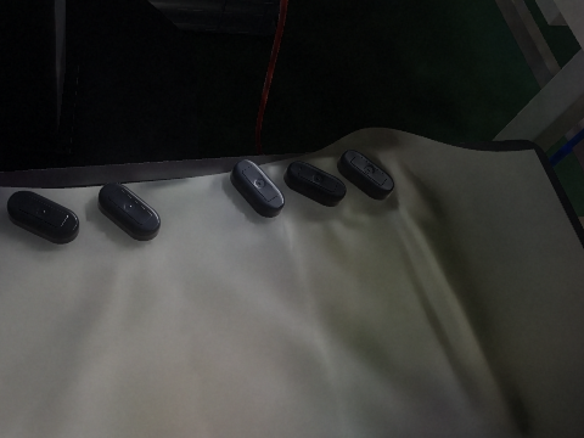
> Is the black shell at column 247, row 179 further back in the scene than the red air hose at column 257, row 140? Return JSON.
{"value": false}
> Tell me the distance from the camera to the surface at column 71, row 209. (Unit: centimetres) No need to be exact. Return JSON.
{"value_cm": 50}
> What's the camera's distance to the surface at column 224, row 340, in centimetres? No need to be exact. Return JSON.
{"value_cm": 48}
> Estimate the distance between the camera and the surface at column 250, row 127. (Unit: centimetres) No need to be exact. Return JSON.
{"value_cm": 128}
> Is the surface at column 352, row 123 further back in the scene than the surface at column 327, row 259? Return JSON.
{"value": true}
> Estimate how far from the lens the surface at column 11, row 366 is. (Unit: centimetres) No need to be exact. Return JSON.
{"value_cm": 43}
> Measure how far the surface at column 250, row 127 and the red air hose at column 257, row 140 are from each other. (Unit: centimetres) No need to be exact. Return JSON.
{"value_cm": 20}
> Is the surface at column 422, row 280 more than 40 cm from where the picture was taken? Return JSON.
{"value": true}
